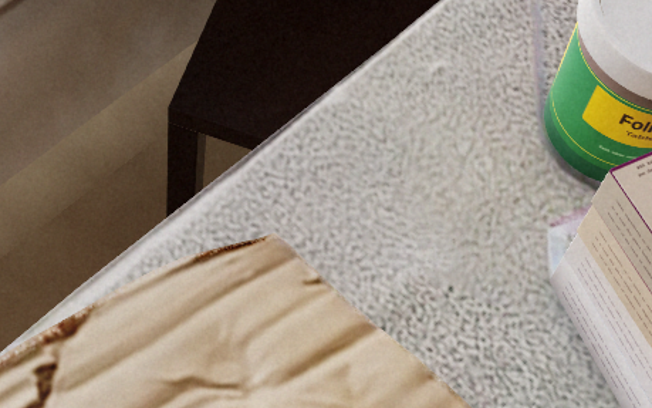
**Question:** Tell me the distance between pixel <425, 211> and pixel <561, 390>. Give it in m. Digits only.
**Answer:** 0.104

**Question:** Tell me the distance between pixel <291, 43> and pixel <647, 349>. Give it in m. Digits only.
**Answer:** 0.949

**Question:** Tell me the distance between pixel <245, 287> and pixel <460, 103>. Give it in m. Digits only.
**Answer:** 0.302

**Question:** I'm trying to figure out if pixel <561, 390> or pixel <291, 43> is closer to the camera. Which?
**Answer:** pixel <561, 390>

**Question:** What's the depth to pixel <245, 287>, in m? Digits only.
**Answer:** 0.367

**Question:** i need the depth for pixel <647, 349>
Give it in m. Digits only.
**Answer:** 0.539

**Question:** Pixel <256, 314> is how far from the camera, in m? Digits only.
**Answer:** 0.363

